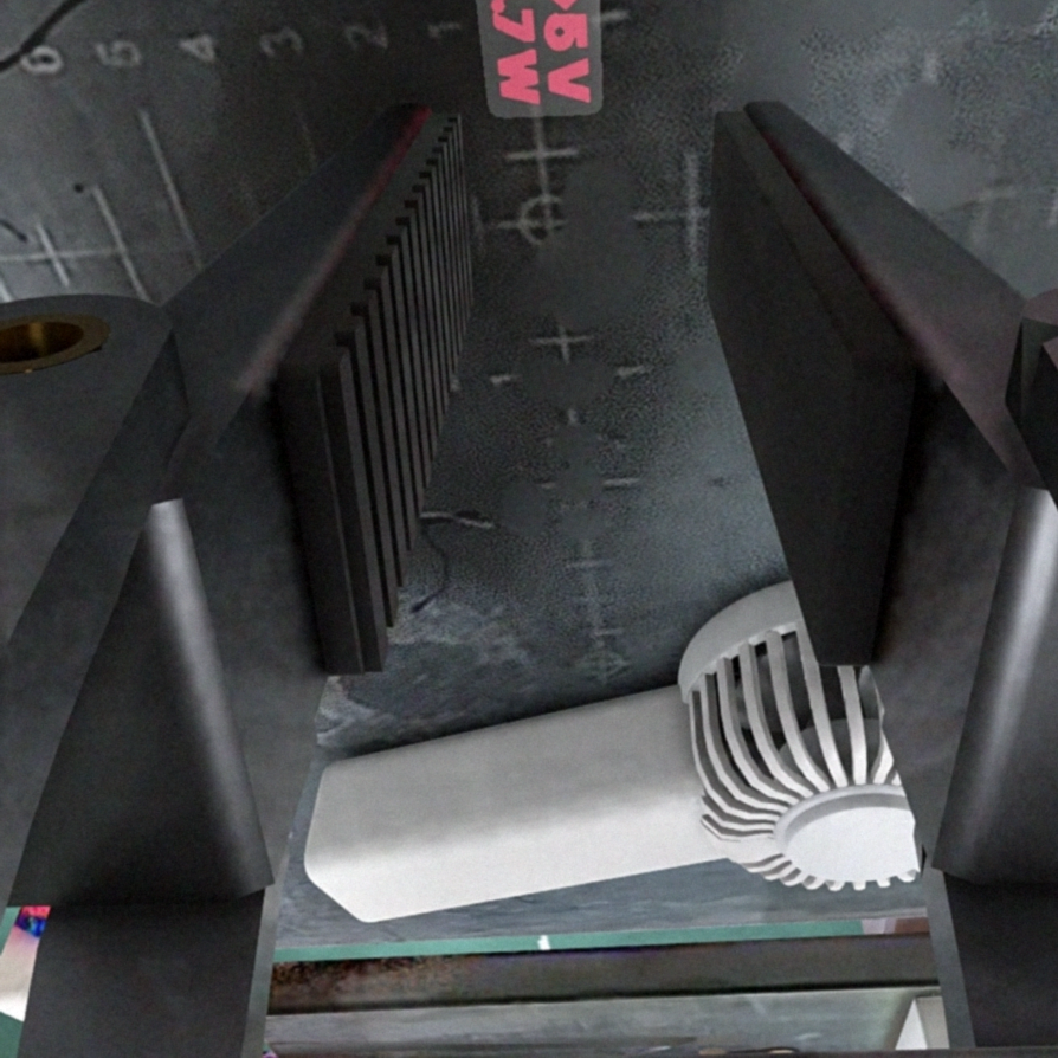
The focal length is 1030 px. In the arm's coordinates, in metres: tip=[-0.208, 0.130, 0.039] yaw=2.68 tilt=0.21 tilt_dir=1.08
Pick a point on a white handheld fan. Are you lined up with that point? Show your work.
White handheld fan: pixel (380, 856)
Going straight down, the gripper lands at: (587, 106)
Gap right in the picture ≈ -0.042 m
Gap up in the picture ≈ -0.139 m
Picture right, in the arm's axes = (cos(yaw), sin(yaw)) = (cos(2.68), sin(2.68)) = (-0.895, 0.445)
Picture up, in the arm's axes = (-sin(yaw), cos(yaw)) = (-0.445, -0.895)
Move = gap right * picture right + gap up * picture up = -0.042 * (-0.895, 0.445) + (-0.139) * (-0.445, -0.895) = (0.099, 0.106) m
New position = tip + move = (-0.208, 0.130) + (0.099, 0.106) = (-0.109, 0.236) m
Distance to move = sqrt(0.099^2 + 0.106^2) = 0.145 m
Lined up (within 0.02 m)? 0.145 >= 0.02, so no
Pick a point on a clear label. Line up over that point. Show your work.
Clear label: pixel (524, 11)
Going straight down, the gripper lands at: (587, 106)
Gap right in the picture ≈ -0.008 m
Gap up in the picture ≈ 0.012 m
Picture right, in the arm's axes = (cos(yaw), sin(yaw)) = (cos(2.68), sin(2.68)) = (-0.895, 0.445)
Picture up, in the arm's axes = (-sin(yaw), cos(yaw)) = (-0.445, -0.895)
Move = gap right * picture right + gap up * picture up = -0.008 * (-0.895, 0.445) + 0.012 * (-0.445, -0.895) = (0.002, -0.014) m
New position = tip + move = (-0.208, 0.130) + (0.002, -0.014) = (-0.206, 0.116) m
Distance to move = sqrt(0.002^2 + (-0.014)^2) = 0.014 m
Lined up before moving (within 0.02 m)? 0.014 < 0.02, so yes
